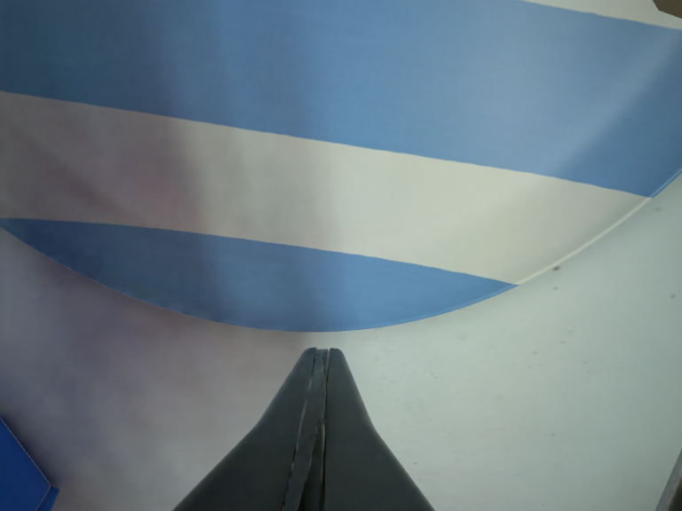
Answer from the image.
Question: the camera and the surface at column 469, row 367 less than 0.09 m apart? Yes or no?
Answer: No.

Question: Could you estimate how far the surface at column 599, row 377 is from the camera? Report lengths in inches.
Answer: About 5.9 in.

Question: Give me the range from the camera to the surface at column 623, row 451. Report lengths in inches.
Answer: About 6.7 in.

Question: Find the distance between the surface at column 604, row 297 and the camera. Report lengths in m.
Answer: About 0.134 m.

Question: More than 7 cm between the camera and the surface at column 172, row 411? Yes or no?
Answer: Yes.

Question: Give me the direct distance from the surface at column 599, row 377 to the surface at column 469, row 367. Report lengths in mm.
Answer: About 45 mm.

